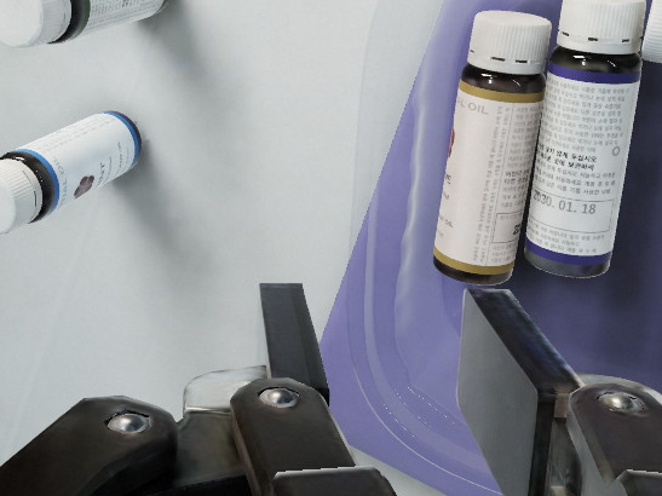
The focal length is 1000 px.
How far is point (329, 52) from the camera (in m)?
0.326
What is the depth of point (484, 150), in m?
0.283
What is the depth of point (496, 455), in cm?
14.7
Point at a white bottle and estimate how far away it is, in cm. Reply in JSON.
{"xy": [566, 174], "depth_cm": 27.5}
